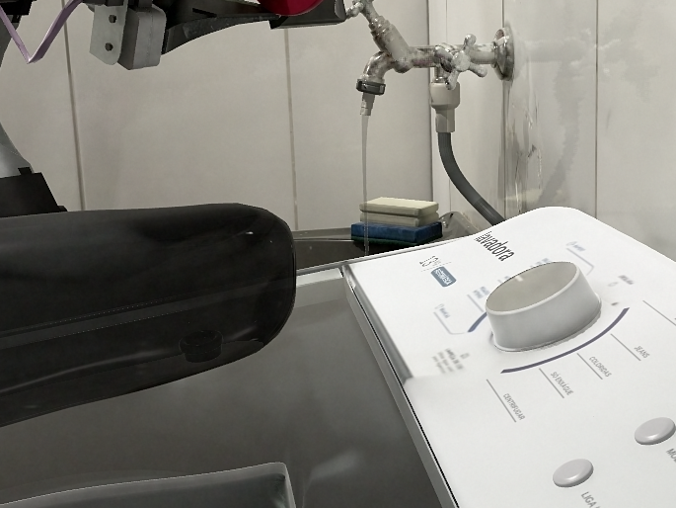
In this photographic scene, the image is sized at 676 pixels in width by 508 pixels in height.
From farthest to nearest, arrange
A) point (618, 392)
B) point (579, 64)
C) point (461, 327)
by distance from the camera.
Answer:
point (579, 64) > point (461, 327) > point (618, 392)

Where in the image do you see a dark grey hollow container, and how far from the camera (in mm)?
[222,284], 637 mm

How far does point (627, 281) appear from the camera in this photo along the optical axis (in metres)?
0.596

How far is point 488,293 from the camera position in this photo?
0.672 m

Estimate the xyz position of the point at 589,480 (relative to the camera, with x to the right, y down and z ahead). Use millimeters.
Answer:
(98, 88, 442)

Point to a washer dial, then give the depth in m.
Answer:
(551, 307), 0.565 m

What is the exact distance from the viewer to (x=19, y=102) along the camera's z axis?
63.65 inches

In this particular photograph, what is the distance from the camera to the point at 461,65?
3.671ft

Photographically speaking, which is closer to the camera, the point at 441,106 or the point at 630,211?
the point at 630,211

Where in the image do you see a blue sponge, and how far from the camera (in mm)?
(381,231), 1420 mm

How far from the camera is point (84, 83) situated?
5.317ft

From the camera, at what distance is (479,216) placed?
4.613ft

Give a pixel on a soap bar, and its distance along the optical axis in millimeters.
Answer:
(427, 213), 1429 millimeters

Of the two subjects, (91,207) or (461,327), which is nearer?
(461,327)

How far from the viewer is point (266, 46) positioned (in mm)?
1637

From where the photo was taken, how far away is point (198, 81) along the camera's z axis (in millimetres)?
1637

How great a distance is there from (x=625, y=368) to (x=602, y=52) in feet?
1.515

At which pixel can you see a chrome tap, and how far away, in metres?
(389, 55), 1.192 metres

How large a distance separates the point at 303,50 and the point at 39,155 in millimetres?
409

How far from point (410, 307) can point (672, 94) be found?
0.244 m

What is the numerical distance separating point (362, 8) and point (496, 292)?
2.101 ft

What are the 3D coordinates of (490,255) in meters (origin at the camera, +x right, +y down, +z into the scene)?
(0.100, 0.001, 0.739)
